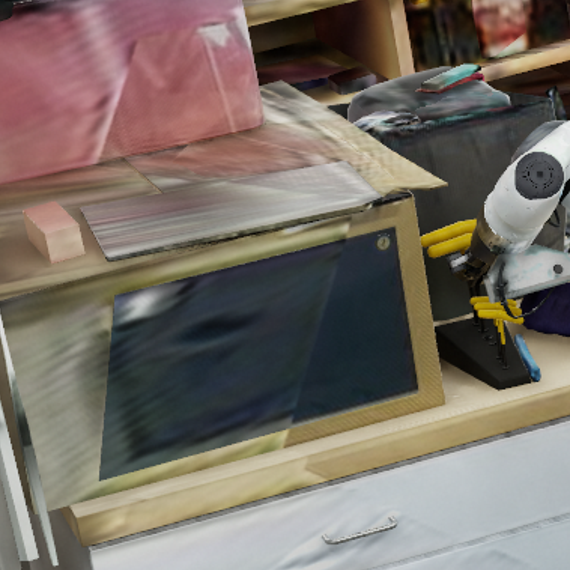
Input: What's the distance to the point at (451, 173) from the camera position?
Output: 14.0 feet
Input: Tell me the distance from the camera to the flat grey rectangular panel at (253, 200).
Output: 12.9 feet
Input: Range to the point at (315, 223)?
Output: 12.6 feet
Input: Is the point at (200, 131) less than 9.1 feet from the camera?
Output: no
Input: Is the point at (420, 137) less than 33 feet out from the lens?
Output: yes
